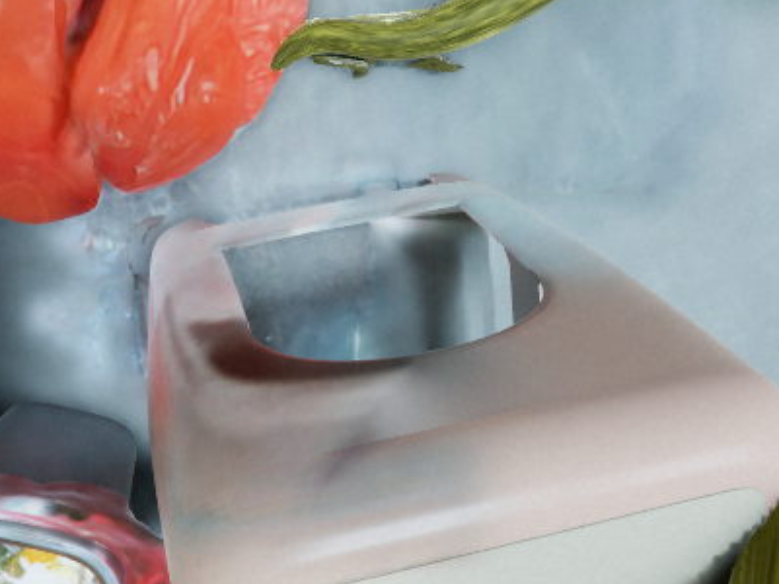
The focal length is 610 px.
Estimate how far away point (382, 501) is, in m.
0.22
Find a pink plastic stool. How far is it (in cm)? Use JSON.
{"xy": [312, 514], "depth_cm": 21.5}
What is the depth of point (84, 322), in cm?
63.9
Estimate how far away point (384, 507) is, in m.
0.22
